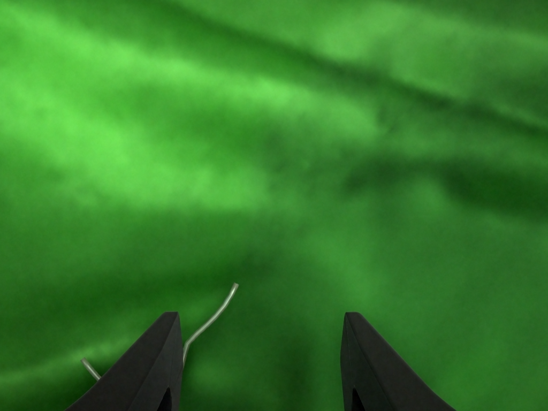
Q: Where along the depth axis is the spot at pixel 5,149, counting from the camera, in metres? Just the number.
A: 0.134
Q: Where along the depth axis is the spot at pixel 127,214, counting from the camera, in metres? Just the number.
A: 0.134
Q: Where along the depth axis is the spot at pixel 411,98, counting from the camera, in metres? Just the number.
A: 0.139
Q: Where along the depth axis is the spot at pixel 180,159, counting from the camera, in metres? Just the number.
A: 0.135
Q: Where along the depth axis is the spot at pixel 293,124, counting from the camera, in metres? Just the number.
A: 0.137
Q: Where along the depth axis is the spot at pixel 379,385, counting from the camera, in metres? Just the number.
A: 0.078
